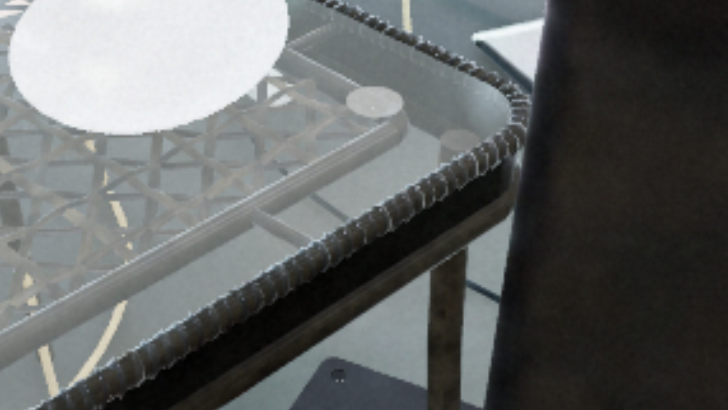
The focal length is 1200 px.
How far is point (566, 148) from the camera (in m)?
0.36
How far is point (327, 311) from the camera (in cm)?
58.7
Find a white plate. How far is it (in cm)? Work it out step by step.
Location: (80, 64)
Endpoints: (12, 38), (285, 38)
Span in pixels = 285 - 12 = 273 px
Actual span: about 15.2 cm
Depth = focal length * actual span / span in pixels = 1200 * 15.2 / 273 = 66.8 cm
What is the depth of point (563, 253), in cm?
38.4
